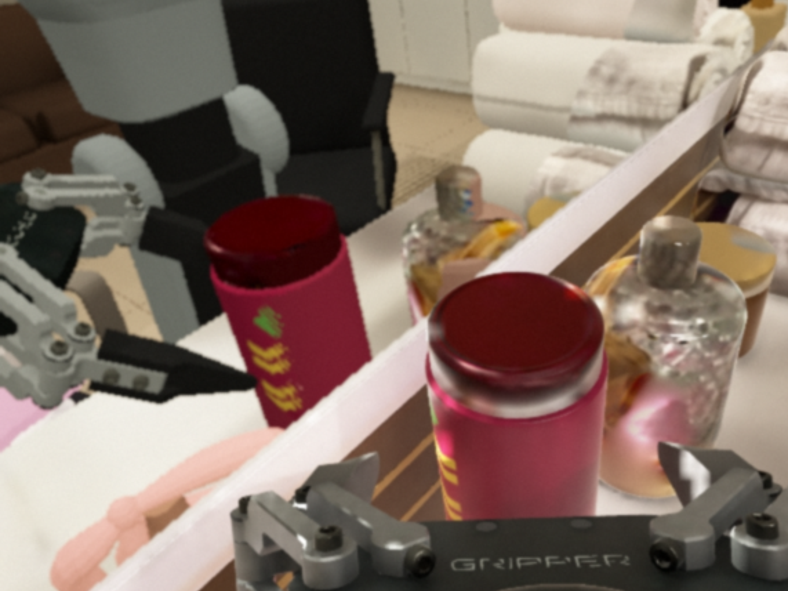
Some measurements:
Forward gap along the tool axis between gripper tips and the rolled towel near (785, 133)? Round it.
~0.26 metres

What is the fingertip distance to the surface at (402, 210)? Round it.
~0.10 metres

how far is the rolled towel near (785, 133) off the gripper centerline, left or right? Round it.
0.21 metres to the right

